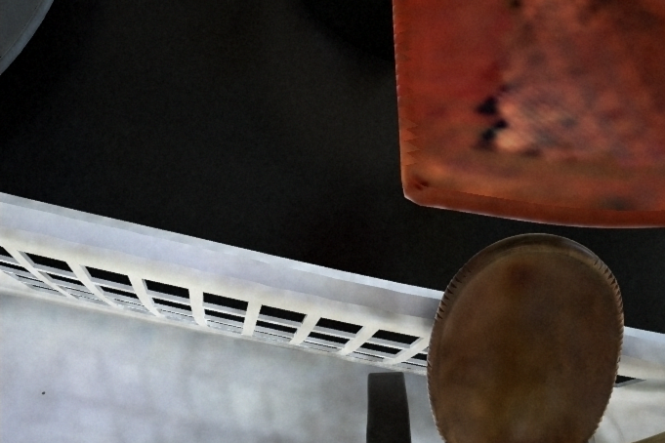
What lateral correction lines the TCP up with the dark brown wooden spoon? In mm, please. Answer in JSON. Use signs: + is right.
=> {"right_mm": -5}
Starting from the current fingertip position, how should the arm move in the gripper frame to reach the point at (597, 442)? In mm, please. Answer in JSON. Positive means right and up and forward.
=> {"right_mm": 46, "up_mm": -69, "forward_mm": 114}
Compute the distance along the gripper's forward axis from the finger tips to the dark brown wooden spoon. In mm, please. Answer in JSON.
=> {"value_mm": 15}
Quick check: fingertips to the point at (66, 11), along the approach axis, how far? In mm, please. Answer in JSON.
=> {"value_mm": 150}
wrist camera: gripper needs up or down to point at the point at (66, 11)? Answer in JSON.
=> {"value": "up"}
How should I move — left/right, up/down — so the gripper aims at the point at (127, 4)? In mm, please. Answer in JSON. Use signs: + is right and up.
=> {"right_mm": -122, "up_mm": 81}
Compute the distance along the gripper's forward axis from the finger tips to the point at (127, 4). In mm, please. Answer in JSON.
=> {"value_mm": 155}
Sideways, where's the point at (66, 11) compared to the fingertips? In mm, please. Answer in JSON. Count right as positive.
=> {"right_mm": -143}
